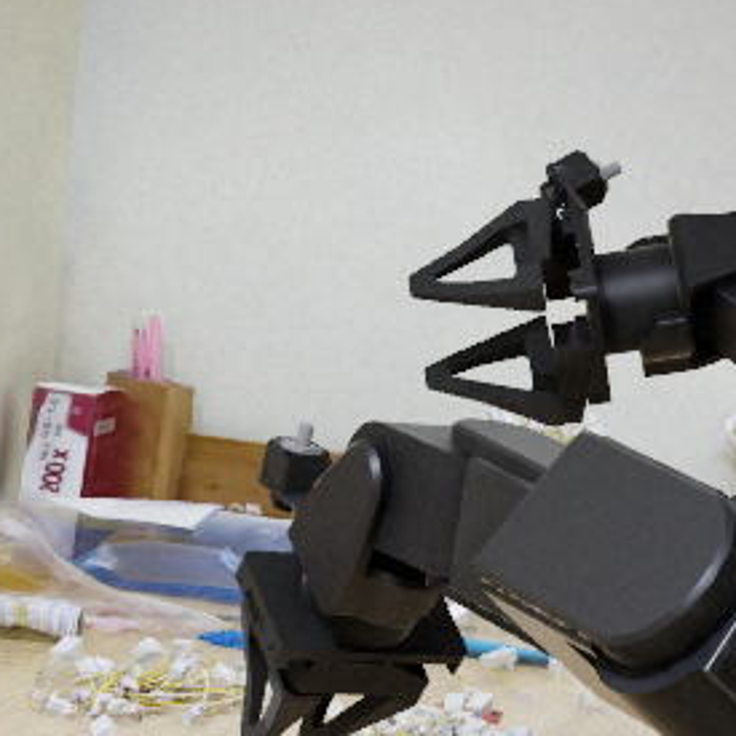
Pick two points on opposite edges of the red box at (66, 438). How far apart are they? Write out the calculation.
Real span ≈ 4.7 cm
Edge pixels: (26, 433), (95, 443)
Span in the image = √((95 − 26)² + (443 − 433)²) = 70 px
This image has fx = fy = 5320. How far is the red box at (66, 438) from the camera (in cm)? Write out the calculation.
Distance = focal length × real span / span in the image = 5320 × 4.7 / 70 = 357.2 cm
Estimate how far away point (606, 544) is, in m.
2.22
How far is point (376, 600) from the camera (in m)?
2.48
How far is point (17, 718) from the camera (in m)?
2.79
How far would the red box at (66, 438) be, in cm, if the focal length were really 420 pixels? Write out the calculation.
Distance = focal length × real span / span in the image = 420 × 4.7 / 70 = 28.2 cm
